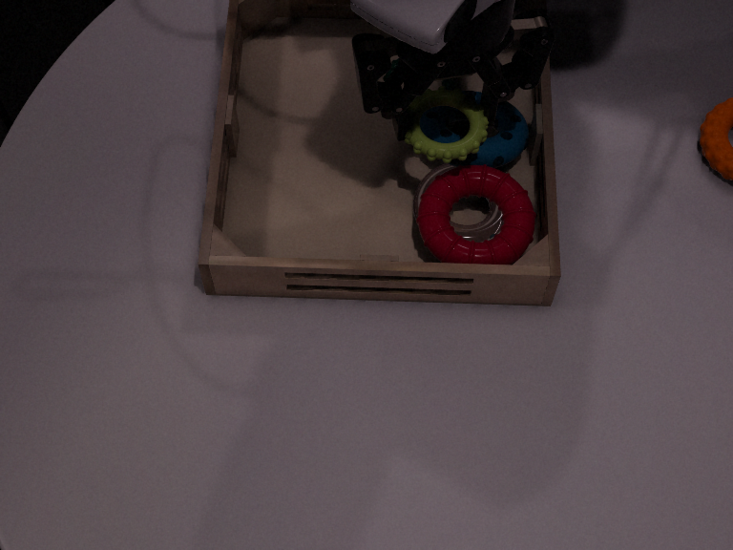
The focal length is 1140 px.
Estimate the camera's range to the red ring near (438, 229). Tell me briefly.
It's 883 mm away.
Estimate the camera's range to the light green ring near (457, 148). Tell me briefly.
It's 861 mm away.
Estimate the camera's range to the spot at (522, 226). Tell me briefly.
It's 887 mm away.
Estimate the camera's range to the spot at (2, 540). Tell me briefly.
It's 818 mm away.
